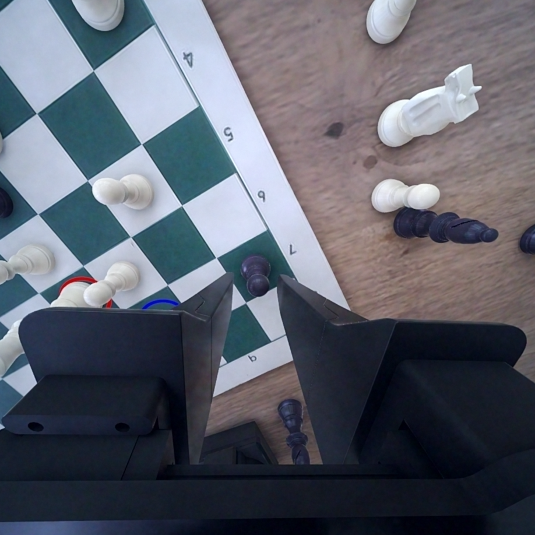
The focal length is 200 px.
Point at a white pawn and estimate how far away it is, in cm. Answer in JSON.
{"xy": [104, 190], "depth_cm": 8.7}
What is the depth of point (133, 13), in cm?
9.5
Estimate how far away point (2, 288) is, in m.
0.132
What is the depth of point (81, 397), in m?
0.035
